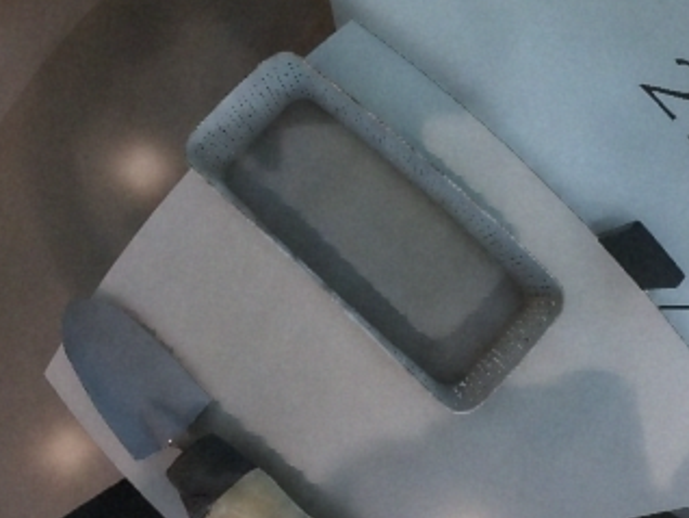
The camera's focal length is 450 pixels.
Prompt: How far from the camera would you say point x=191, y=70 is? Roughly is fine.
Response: Point x=191, y=70 sits about 1.20 metres away.

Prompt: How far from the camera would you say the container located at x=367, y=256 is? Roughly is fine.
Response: The container located at x=367, y=256 sits about 0.30 metres away.

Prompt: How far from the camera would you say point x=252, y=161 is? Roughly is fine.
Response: Point x=252, y=161 sits about 0.32 metres away.

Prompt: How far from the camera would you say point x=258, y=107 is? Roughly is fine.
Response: Point x=258, y=107 sits about 0.30 metres away.

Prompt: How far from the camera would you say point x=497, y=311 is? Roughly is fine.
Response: Point x=497, y=311 sits about 0.29 metres away.

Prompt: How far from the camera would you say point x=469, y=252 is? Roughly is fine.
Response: Point x=469, y=252 sits about 0.30 metres away.

